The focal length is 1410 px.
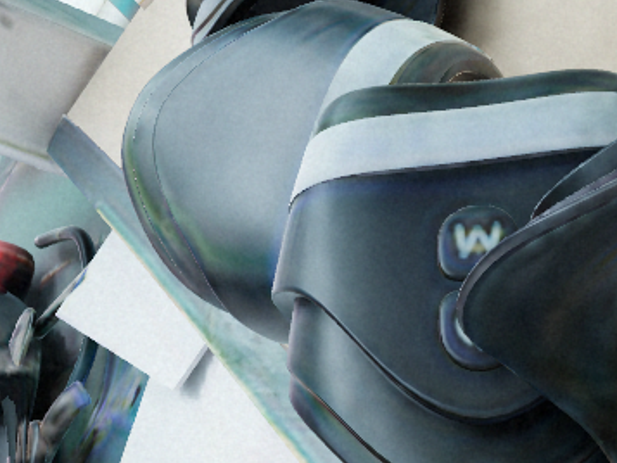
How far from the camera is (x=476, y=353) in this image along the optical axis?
157mm

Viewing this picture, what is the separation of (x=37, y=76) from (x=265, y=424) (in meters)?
0.153

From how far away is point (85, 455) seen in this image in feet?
1.245

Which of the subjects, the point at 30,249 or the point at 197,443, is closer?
the point at 197,443

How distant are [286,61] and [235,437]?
85mm

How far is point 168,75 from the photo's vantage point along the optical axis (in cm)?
23.7

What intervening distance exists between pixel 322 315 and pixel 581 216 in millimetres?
58

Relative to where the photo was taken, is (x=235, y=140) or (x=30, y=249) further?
(x=30, y=249)

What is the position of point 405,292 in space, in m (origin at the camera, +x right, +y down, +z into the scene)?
(0.011, 0.007, 0.163)

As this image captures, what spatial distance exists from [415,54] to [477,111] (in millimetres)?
33

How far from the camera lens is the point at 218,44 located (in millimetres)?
233

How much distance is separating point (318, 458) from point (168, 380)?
0.076 meters

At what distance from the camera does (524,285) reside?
0.131m

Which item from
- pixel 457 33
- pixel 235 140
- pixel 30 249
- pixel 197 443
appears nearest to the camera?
pixel 235 140

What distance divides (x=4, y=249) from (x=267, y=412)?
216 mm

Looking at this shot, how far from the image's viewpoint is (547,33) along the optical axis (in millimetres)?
222

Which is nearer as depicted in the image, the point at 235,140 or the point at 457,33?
the point at 235,140

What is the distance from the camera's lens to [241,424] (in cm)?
26.9

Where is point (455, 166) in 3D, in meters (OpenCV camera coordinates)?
(0.018, -0.008, 0.171)

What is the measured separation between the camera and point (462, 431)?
15.8 centimetres

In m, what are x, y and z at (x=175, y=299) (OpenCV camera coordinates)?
(-0.026, 0.014, 0.283)

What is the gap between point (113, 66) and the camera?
1.225 ft

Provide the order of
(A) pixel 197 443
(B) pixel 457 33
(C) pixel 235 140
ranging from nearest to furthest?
1. (C) pixel 235 140
2. (B) pixel 457 33
3. (A) pixel 197 443
